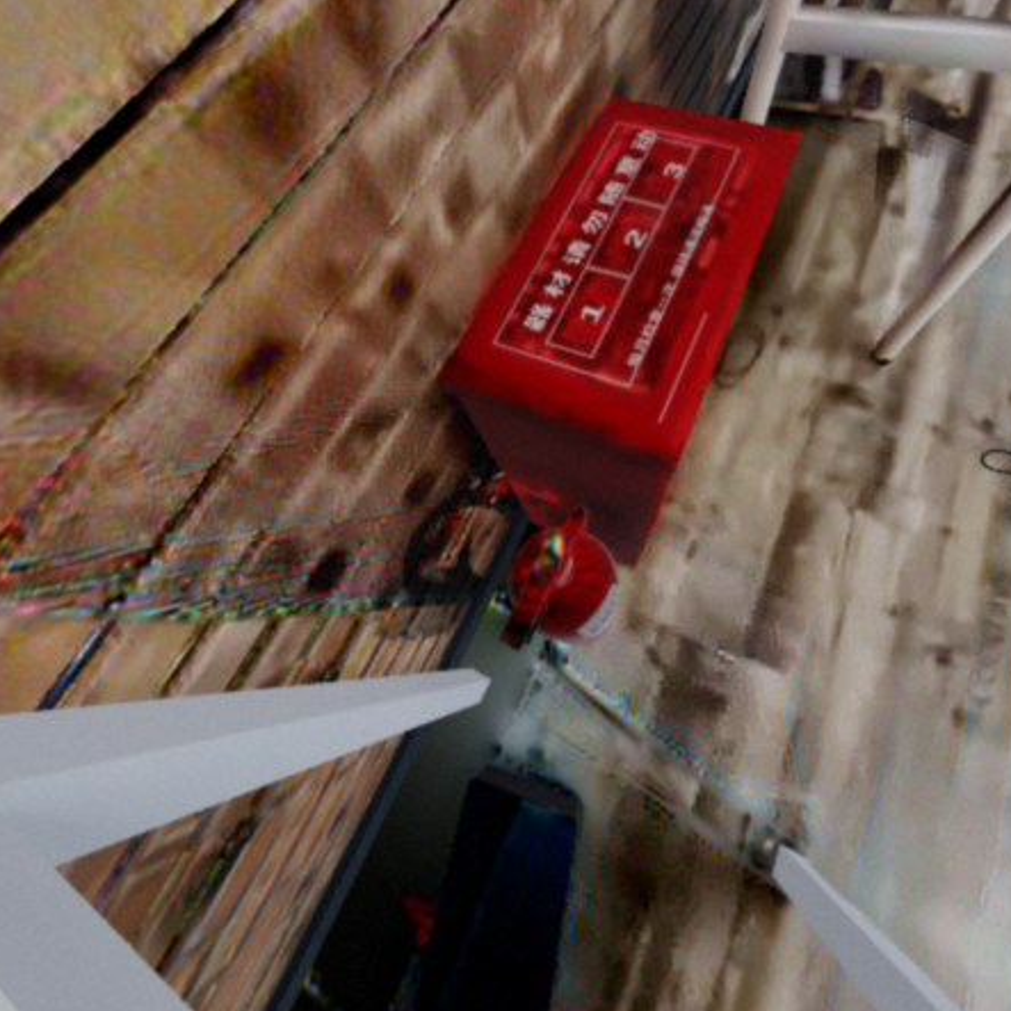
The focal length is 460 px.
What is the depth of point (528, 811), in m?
0.616
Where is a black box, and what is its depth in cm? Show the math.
Pixel: (489, 950)
Edge pixels: (440, 887), (563, 918)
Apparent size = √((563 - 440)² + (918 - 887)²) = 127 px
Real size ≈ 16.2 cm
Distance = focal length × real size / apparent size = 460 × 16.2 / 127 = 58.7 cm
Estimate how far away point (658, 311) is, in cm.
37.2
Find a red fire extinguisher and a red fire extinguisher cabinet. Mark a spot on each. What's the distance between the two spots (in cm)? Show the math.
Red fire extinguisher: pixel (555, 601), depth ≈ 45.5 cm
Red fire extinguisher cabinet: pixel (621, 275), depth ≈ 39.0 cm
Gap in the image plane ≈ 30.2 cm
Depth gap = 45.5 - 39.0 = 6.5 cm
Distance = √(gap in the image plane² + depth gap²) = √(30.2² + 6.5²) = 30.9 cm
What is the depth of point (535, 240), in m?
0.420
